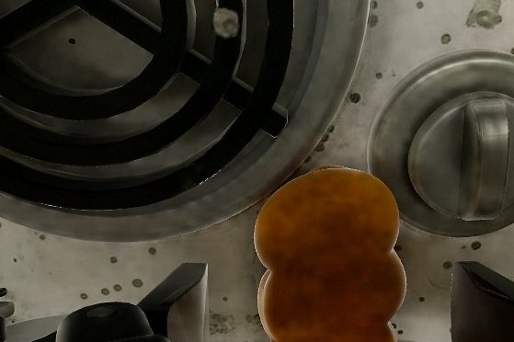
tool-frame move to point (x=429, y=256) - 0.032 m to the right, 0.005 m up, 0.020 m forward.
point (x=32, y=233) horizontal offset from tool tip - 0.088 m to the left.
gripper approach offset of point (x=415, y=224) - 0.012 m.
